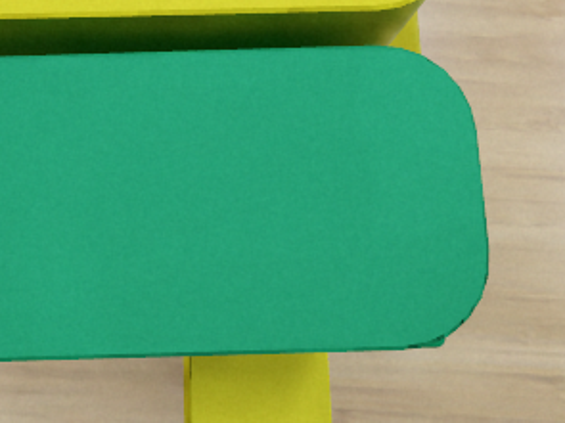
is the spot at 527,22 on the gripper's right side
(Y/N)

Y

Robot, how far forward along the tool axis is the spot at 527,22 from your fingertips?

193 mm

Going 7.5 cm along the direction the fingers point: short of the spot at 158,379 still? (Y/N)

Y

